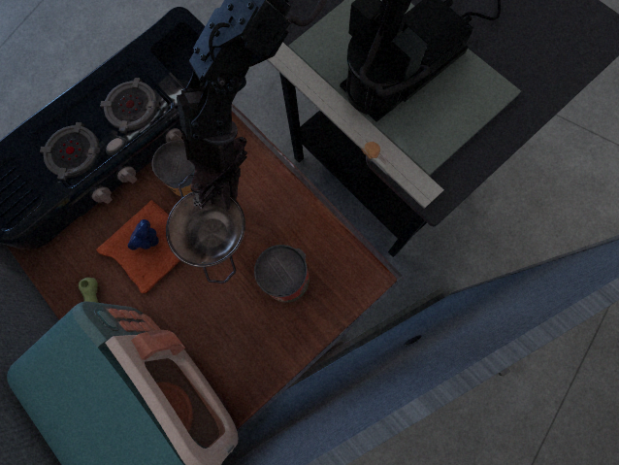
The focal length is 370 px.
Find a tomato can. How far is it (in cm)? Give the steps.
Pixel: (276, 268)
Edge pixels: (281, 244), (281, 301)
Apparent size = 301 - 244 = 57 px
Actual size ~ 7.6 cm
Depth = focal length * actual size / apparent size = 370 * 7.6 / 57 = 49.3 cm
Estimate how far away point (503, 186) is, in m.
1.25
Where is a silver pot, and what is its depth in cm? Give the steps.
Pixel: (208, 227)
Edge pixels: (167, 218), (241, 241)
Apparent size = sqrt((241 - 167)**2 + (241 - 218)**2) = 77 px
Actual size ~ 9.6 cm
Depth = focal length * actual size / apparent size = 370 * 9.6 / 77 = 46.1 cm
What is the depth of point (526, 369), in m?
1.12
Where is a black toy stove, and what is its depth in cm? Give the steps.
Pixel: (115, 114)
Edge pixels: (65, 91), (134, 182)
Apparent size = sqrt((134 - 65)**2 + (182 - 91)**2) = 114 px
Actual size ~ 18.1 cm
Depth = focal length * actual size / apparent size = 370 * 18.1 / 114 = 58.7 cm
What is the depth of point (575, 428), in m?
1.08
